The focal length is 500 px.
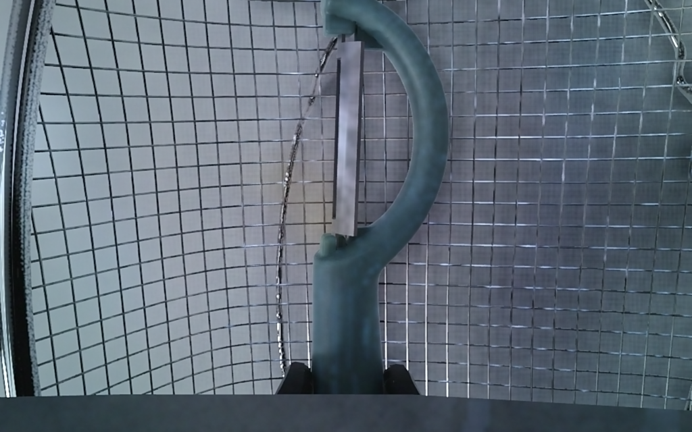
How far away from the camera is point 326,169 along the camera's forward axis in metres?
0.161

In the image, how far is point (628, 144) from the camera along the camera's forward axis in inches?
5.71

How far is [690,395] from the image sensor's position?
144 mm

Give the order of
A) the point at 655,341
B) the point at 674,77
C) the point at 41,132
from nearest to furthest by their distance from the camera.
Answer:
the point at 674,77 → the point at 655,341 → the point at 41,132

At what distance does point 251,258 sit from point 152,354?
0.181ft

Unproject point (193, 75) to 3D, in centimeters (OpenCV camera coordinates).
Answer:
(-5.0, -4.6, 16.2)

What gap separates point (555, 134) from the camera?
0.148 metres

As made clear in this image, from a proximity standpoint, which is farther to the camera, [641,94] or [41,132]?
[41,132]

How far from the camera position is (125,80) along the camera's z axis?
0.166 meters

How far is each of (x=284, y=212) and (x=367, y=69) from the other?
5.1 cm

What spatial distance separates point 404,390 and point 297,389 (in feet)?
0.087

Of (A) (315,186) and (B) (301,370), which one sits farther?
(A) (315,186)

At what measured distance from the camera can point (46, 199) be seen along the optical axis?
18.0 centimetres

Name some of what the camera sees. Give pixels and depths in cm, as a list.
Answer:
- teal peeler (338, 345): 12.7 cm
- silver wire mesh basket (31, 52): 9.7 cm

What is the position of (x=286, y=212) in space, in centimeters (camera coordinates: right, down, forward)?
(-1.8, -0.1, 15.3)

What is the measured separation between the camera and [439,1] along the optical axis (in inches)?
5.76

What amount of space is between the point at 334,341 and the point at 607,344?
0.297 ft

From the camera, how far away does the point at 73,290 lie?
12.1 cm
